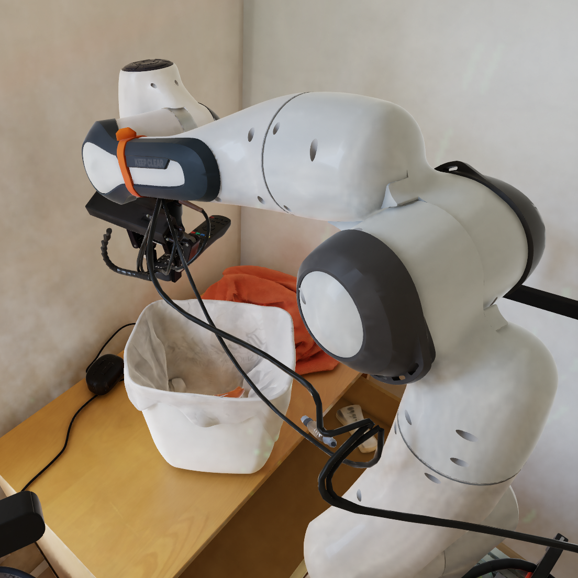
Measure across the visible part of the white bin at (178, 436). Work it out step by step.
True size ~ 21.5 cm
Opposite edges: (150, 432), (272, 450)
Apparent size = sqrt((272 - 150)**2 + (450 - 432)**2) = 123 px
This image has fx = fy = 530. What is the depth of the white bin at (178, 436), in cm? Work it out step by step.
Distance from the camera = focal length * true size / apparent size = 530 * 21.5 / 123 = 92.6 cm
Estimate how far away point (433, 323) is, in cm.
36.3
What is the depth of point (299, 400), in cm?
114.7
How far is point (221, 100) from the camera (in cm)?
121.5
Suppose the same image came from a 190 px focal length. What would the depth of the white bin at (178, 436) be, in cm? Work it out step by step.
Distance from the camera = focal length * true size / apparent size = 190 * 21.5 / 123 = 33.2 cm
